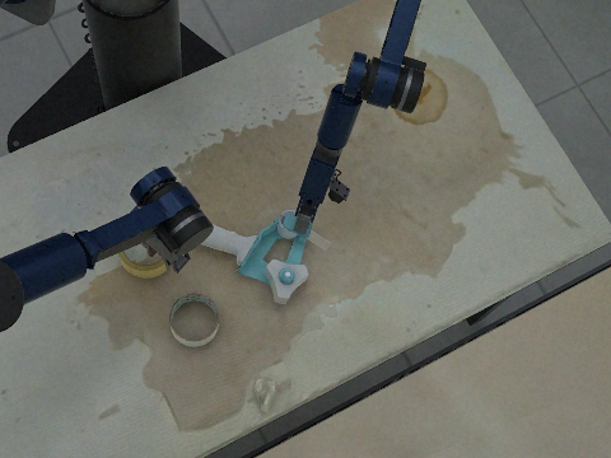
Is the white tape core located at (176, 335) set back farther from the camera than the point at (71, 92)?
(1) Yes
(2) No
(2) No
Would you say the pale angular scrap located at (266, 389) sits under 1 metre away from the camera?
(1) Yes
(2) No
(2) No
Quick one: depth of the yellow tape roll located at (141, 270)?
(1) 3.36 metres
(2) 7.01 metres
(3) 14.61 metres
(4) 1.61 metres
(4) 1.61 metres
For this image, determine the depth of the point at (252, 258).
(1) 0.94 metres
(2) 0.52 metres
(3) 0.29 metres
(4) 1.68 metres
(4) 1.68 metres
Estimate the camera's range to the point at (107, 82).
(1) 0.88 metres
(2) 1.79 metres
(2) 1.79 metres
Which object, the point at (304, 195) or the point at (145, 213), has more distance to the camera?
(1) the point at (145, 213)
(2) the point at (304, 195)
(2) the point at (304, 195)
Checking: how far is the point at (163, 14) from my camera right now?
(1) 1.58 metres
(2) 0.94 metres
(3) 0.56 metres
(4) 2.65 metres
(1) 1.58 metres
